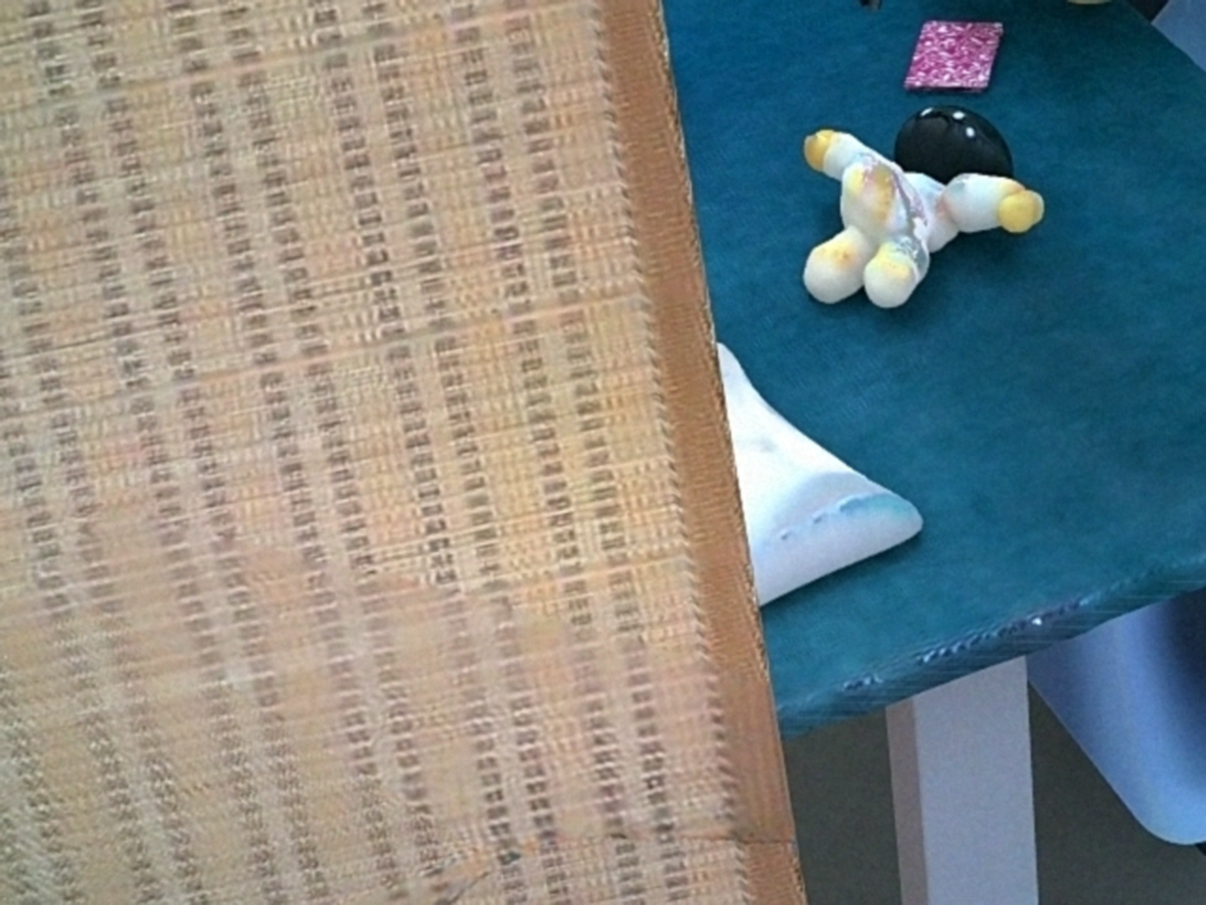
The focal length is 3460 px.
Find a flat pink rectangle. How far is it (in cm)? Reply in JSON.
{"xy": [958, 55], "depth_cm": 247.7}
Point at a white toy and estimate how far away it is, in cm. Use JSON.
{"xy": [888, 204], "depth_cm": 224.2}
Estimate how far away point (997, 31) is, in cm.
249.8
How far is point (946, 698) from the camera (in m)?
2.17
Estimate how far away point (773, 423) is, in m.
2.11
